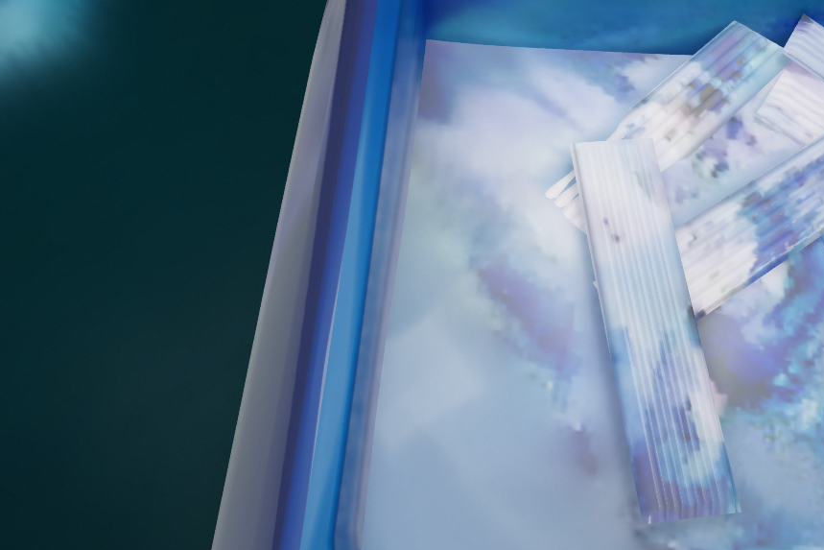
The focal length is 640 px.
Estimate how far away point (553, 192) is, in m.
0.389
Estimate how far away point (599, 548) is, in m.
0.334
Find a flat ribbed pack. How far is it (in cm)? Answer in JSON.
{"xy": [779, 232], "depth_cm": 38.4}
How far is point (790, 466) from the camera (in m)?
0.352
